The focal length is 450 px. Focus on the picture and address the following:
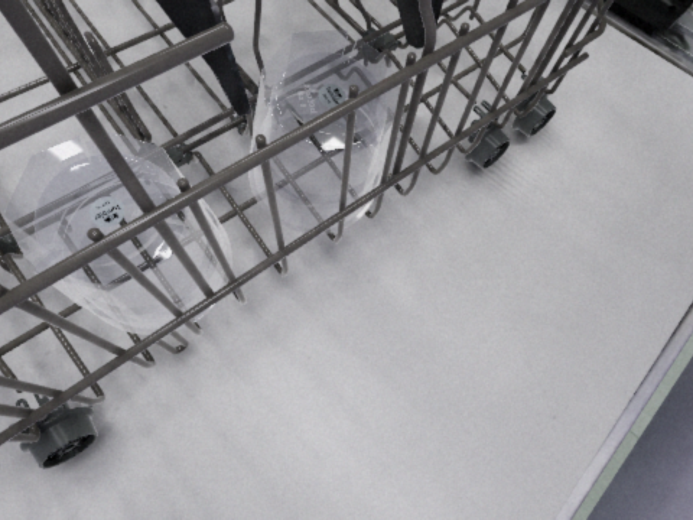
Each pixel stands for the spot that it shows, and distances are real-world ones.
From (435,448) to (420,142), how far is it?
22.8 centimetres

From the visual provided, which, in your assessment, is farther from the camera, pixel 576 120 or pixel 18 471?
pixel 576 120

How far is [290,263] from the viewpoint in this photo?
31.4 centimetres

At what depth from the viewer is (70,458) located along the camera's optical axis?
0.822ft

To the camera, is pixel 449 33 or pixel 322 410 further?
pixel 449 33

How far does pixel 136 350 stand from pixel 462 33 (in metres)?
0.20

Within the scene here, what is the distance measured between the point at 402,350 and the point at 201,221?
174 millimetres

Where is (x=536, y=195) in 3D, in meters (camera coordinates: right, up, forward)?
(0.148, 0.050, 0.344)

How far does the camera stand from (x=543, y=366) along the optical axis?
11.53 inches

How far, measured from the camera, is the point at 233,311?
299 millimetres

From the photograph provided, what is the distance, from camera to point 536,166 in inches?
13.95

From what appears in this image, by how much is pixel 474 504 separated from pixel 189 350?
19.7 cm

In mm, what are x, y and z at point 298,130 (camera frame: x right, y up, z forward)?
(-17, 45, 156)

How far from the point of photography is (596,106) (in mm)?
382

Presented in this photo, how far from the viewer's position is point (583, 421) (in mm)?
280

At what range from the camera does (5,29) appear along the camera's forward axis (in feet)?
1.26

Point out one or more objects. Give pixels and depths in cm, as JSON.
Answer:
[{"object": "grey wire dish rack", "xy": [35, 431], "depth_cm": 22.2}]

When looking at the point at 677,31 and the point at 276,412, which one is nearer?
the point at 276,412
